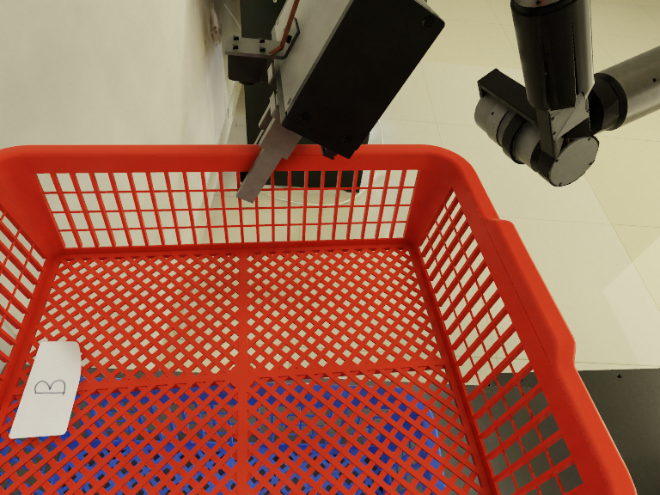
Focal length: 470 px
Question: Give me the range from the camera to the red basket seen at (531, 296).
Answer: Roughly 0.254 metres

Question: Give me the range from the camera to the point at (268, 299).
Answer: Roughly 0.353 metres

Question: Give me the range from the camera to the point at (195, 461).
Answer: Roughly 0.273 metres

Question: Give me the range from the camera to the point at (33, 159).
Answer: Roughly 0.310 metres

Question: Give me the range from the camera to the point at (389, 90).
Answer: Roughly 0.236 metres

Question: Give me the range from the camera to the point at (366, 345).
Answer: Roughly 0.334 metres

